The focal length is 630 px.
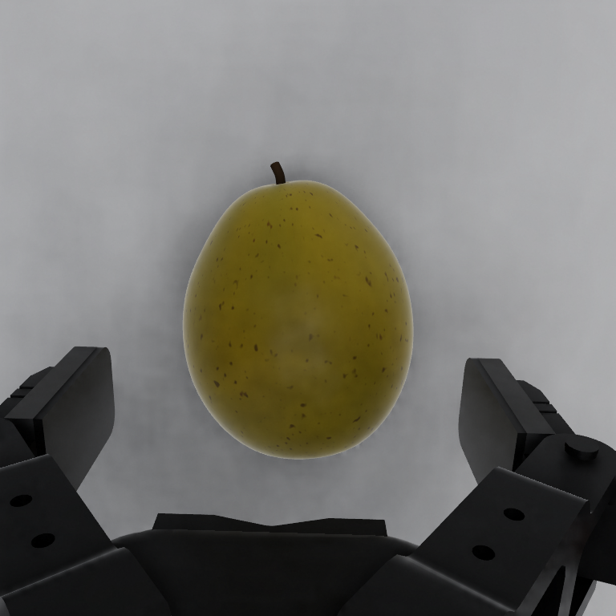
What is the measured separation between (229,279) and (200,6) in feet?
0.257

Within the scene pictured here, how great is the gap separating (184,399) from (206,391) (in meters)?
0.055

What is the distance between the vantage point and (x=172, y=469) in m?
0.208

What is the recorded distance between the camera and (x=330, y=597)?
7.1 centimetres

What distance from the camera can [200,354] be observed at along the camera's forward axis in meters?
0.145

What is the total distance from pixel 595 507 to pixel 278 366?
0.221 feet

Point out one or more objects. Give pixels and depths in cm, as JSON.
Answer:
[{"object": "yellow green pear", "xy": [330, 374], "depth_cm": 13.4}]

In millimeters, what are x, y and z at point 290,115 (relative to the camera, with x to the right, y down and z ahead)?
(-5, -53, 172)

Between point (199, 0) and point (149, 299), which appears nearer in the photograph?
point (199, 0)

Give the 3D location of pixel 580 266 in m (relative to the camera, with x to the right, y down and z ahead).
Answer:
(0.080, -0.012, 0.184)

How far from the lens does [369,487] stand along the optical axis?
0.684ft

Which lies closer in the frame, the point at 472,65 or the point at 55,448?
the point at 55,448

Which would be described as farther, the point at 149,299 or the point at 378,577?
the point at 149,299

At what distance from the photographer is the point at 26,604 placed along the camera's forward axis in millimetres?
57

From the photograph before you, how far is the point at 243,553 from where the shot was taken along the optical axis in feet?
0.253

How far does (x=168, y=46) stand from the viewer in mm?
168

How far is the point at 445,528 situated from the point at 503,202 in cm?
12.5

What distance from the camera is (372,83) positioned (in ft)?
0.556
